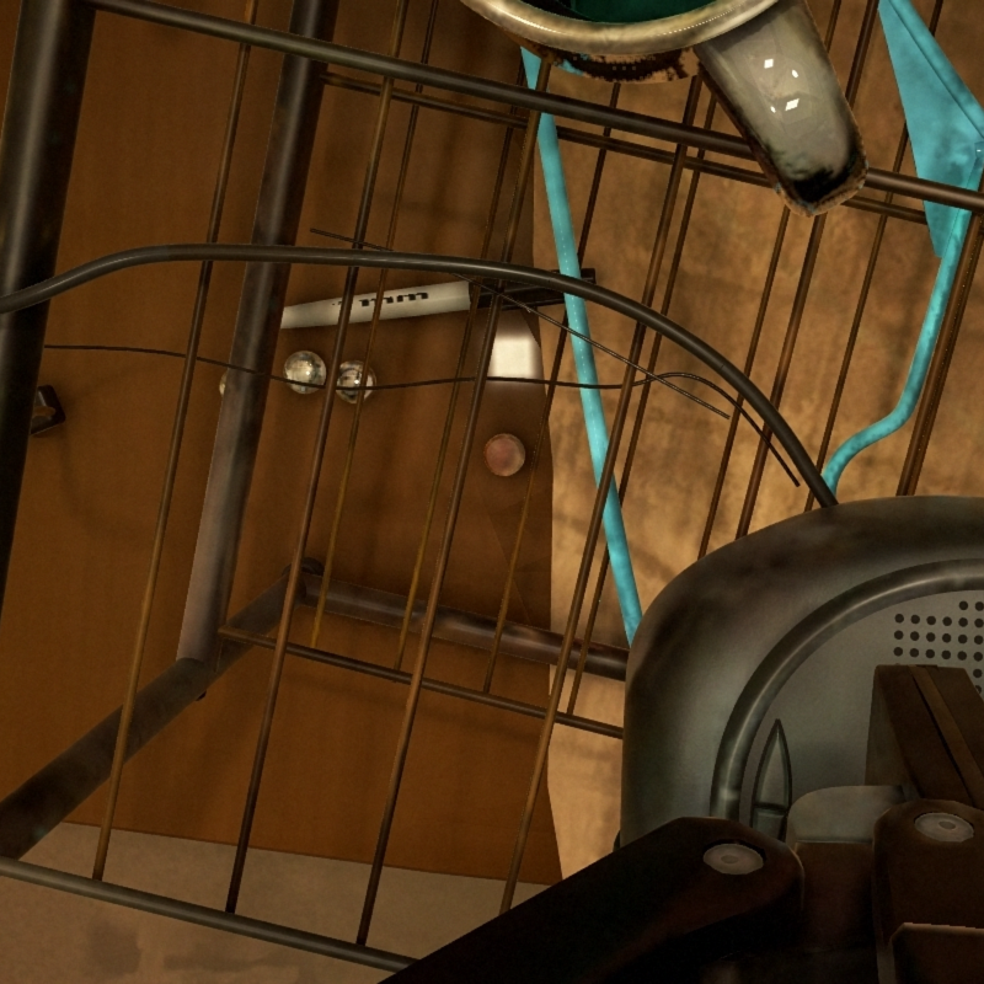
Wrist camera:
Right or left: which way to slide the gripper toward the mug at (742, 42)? Looks like left.
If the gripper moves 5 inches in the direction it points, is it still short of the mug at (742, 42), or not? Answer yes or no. no
